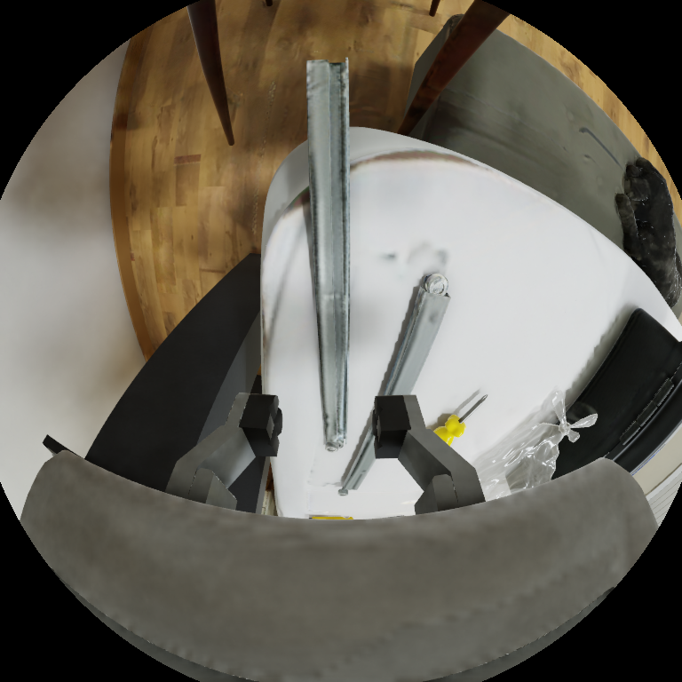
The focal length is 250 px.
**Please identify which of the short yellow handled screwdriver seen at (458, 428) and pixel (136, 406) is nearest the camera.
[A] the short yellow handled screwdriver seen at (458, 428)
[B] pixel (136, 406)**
[A] the short yellow handled screwdriver seen at (458, 428)

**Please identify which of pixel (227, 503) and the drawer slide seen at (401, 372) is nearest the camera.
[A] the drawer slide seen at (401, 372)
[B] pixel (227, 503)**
[B] pixel (227, 503)

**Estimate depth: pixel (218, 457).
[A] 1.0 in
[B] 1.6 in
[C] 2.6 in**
[C] 2.6 in

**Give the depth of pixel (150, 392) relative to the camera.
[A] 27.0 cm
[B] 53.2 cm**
[A] 27.0 cm

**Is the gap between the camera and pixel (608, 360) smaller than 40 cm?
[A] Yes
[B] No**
[A] Yes

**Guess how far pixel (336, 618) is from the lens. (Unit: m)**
0.025 m

